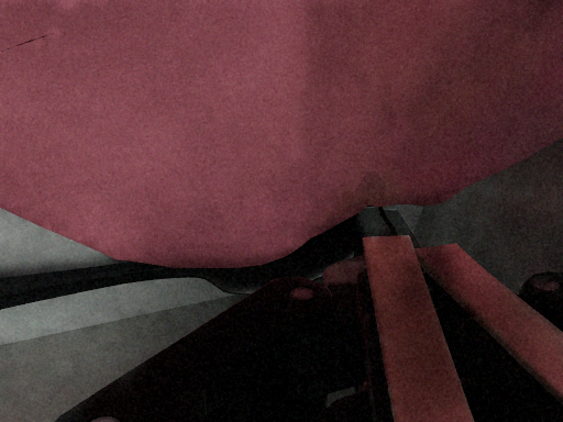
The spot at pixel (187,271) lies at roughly 6 in from the camera.
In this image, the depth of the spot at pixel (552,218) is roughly 6 in.
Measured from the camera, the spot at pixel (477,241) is 7 in away.
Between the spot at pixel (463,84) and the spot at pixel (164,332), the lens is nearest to the spot at pixel (463,84).
